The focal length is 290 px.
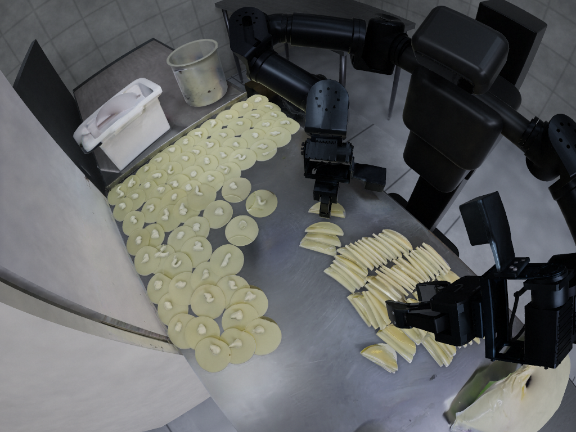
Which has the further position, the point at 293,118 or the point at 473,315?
the point at 293,118

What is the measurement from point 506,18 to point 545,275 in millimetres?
579

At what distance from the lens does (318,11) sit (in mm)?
1608

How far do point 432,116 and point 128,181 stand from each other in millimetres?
925

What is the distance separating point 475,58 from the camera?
1.042 feet

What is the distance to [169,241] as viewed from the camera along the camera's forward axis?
75.3 centimetres

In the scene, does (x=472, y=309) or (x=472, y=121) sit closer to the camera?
(x=472, y=309)

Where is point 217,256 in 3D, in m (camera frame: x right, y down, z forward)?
(-0.178, 0.104, 0.716)

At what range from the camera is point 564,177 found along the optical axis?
1.075ft

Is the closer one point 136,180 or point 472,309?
point 472,309

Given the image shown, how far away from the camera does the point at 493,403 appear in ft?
1.350

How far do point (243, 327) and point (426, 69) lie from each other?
69.2 cm

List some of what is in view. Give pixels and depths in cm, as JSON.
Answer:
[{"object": "folded dough", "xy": [378, 355], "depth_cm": 54.2}, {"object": "white plastic tub", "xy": [134, 131], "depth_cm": 85.0}]

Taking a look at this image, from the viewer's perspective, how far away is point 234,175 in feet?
2.759

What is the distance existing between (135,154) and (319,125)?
0.729m

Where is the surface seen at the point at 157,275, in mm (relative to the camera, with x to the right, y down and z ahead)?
(-347, 157, 704)

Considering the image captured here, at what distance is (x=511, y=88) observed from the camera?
18.34 inches

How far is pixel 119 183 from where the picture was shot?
2.904 feet
